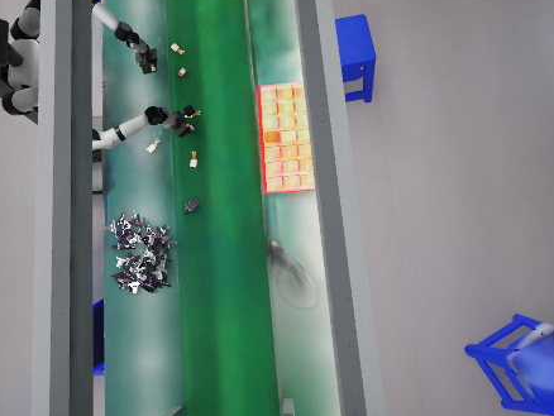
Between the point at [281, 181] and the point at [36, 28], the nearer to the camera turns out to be the point at [36, 28].
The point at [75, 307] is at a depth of 5 ft.
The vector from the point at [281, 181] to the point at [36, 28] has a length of 4 ft.
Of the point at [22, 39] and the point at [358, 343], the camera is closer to the point at [358, 343].
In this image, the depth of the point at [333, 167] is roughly 5 ft.
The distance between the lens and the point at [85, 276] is 5 ft.
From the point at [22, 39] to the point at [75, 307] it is 4 ft.
